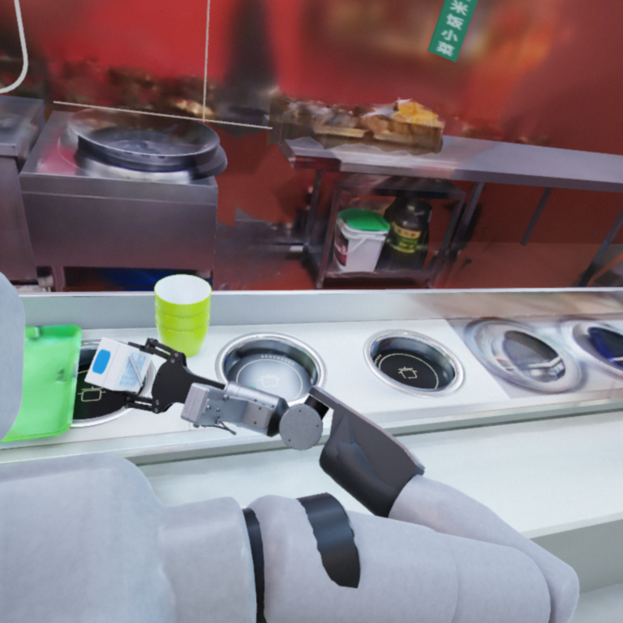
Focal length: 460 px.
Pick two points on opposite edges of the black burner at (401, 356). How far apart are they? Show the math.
Actual span ≈ 23.6 cm
Edge pixels: (367, 339), (460, 386)
Span in the image = √((460 − 367)² + (386 − 339)²) = 104 px
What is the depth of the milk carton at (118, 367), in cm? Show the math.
Actual span ≈ 6.2 cm
Edge pixels: (111, 390), (126, 344)
Span in the image = √((126 − 111)² + (390 − 344)²) = 48 px
Depth = focal length × actual span / span in the image = 460 × 6.2 / 48 = 59.4 cm
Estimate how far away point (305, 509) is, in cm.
35.2
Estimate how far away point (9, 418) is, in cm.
24.8
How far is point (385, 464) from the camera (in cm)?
57.1
